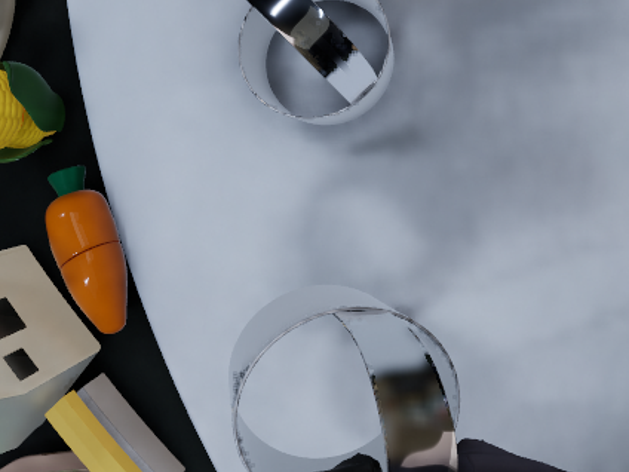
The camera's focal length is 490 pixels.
- Left or right of the claw is the yellow toy food?
= left
- For alignment with the yellow toy food, how much vertical motion in the tool frame does the gripper need? Report lengths in centimeters.
= up by 11
- What's the camera's distance to the yellow toy food? Report lengths in centimeters. Just the number.
= 16
- Relative to the gripper, where exactly is the orange toy vegetable: left/right, above/below, ahead/behind? Report lengths in centimeters.
= left by 14, up by 5 and forward by 9
- How far ahead of the fingertips, along the gripper's axis, is the yellow grey block near (x=106, y=410)? Report lengths in centimeters. Just the number.
= 12
- Where does the yellow grey block near (x=106, y=410) sit laterally compared with the fingertips? Report lengths in centimeters.
= left by 15
